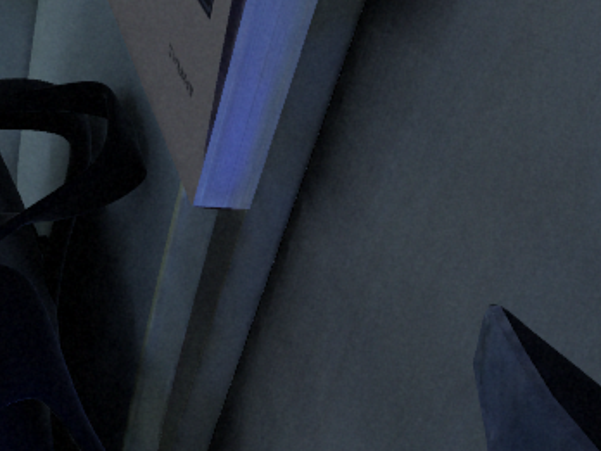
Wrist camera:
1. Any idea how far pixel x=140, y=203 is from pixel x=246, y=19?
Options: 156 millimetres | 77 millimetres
156 millimetres
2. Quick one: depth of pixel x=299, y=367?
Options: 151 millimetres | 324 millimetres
324 millimetres
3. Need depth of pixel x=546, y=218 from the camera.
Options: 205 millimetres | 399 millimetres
205 millimetres
